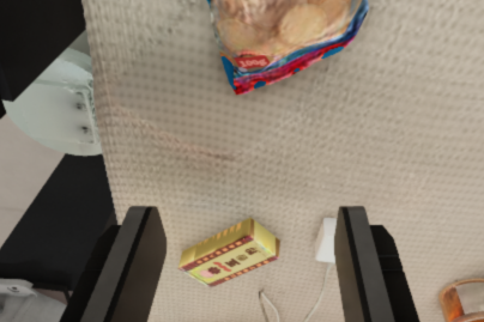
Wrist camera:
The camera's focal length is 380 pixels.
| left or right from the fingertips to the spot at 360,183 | right |
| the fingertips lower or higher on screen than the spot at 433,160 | lower |
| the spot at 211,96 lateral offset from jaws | left: 0.049 m |
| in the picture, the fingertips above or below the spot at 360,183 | below |
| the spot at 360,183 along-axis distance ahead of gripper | 0.216 m |
